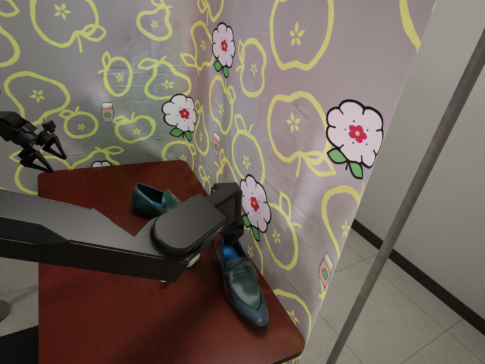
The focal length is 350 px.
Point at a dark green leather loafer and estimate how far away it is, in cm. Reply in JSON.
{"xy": [231, 261], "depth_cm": 97.3}
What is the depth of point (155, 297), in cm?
93.9
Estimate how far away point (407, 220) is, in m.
2.24
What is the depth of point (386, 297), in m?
2.08
